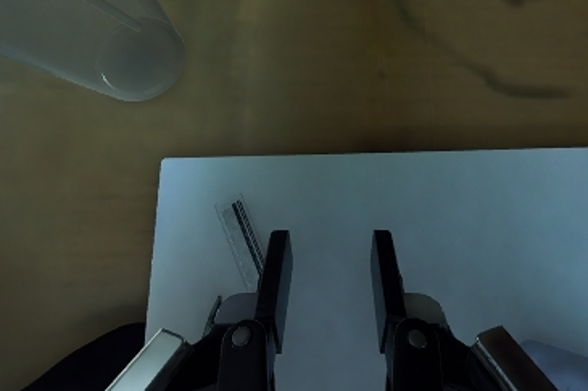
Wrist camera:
Question: Compared with the jaws, is the small clear rectangular strip located at (240, 229) on the left or the right? Answer in JSON.
Answer: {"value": "left"}

Question: Does the TCP fall short of the point at (561, 229) after 2 centimeters along its heading? Answer in JSON.
Answer: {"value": true}

Question: How far left/right must the TCP travel to sit in line with the point at (532, 246)? Answer in cm. Answer in JSON. Count right as positive.
Answer: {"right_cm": 11.4}

